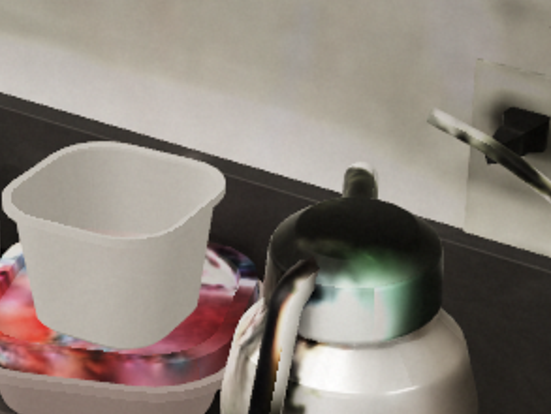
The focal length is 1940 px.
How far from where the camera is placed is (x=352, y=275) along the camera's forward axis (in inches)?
34.99

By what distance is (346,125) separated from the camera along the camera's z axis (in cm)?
108.8

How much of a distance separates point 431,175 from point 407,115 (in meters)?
0.036

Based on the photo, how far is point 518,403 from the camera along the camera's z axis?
42.16 inches

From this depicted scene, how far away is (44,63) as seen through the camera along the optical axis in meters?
1.203

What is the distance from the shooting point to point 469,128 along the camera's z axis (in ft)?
3.223

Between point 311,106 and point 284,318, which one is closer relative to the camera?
point 284,318

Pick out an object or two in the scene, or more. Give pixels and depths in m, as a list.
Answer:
- plastic tub (126, 222): 1.113 m
- steel coffee pot (292, 396): 0.900 m

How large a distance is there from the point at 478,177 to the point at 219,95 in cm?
17.2

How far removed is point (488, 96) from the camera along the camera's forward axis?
1027mm

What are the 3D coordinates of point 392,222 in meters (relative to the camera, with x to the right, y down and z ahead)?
(0.055, 0.008, 0.920)

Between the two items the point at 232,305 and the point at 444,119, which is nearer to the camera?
the point at 444,119

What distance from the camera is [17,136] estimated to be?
121.6cm

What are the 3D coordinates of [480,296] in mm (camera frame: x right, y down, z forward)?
(111, 48, 1058)

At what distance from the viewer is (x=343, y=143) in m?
1.095

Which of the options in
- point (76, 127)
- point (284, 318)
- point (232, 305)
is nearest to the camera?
point (284, 318)

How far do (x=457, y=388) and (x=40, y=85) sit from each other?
40.6 cm

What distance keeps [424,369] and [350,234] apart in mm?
71
